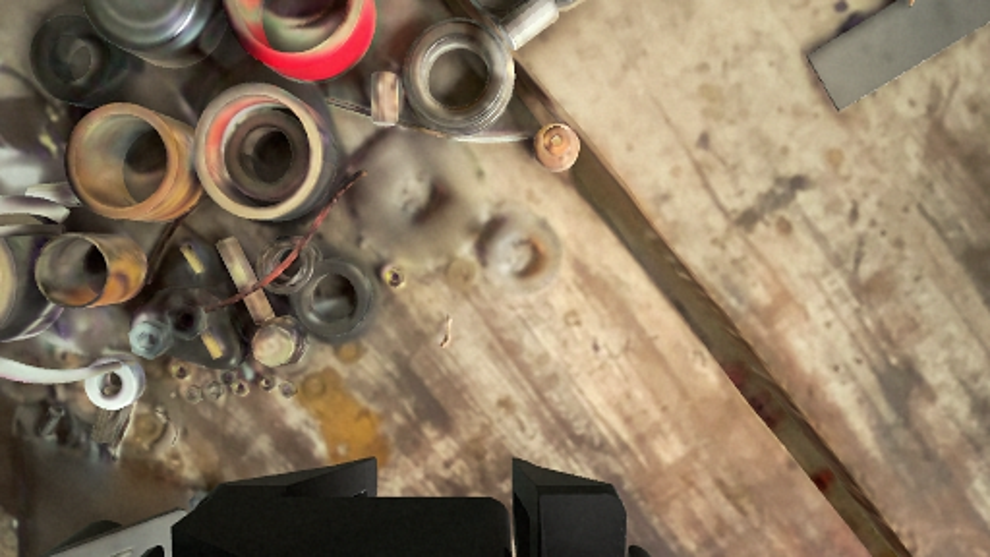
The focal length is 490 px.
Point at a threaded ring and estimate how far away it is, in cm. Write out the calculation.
Position in the image: (465, 117)
Edge pixels: (402, 76), (513, 76)
Span in pixels = 513 - 402 = 111 px
Real span ≈ 4.2 cm
Distance from the camera = focal length * real span / span in pixels = 490 * 4.2 / 111 = 18.5 cm
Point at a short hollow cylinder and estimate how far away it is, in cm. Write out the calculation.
Position in the image: (87, 142)
Edge pixels: (133, 104), (133, 219)
Span in pixels = 219 - 104 = 115 px
Real span ≈ 4.2 cm
Distance from the camera = focal length * real span / span in pixels = 490 * 4.2 / 115 = 17.9 cm
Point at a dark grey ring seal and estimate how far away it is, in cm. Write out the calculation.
Position in the image: (306, 310)
Edge pixels: (309, 330), (360, 267)
Span in pixels = sqrt((360 - 309)^2 + (330 - 267)^2) = 81 px
Real span ≈ 3.3 cm
Distance from the camera = focal length * real span / span in pixels = 490 * 3.3 / 81 = 20.0 cm
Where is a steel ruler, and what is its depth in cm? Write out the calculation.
Position in the image: (876, 64)
Edge pixels: (884, 7), (918, 64)
Span in pixels = sqrt((918 - 884)^2 + (64 - 7)^2) = 66 px
Real span ≈ 2.5 cm
Distance from the camera = focal length * real span / span in pixels = 490 * 2.5 / 66 = 18.6 cm
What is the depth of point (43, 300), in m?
0.198
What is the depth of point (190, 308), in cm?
19.6
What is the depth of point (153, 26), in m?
0.178
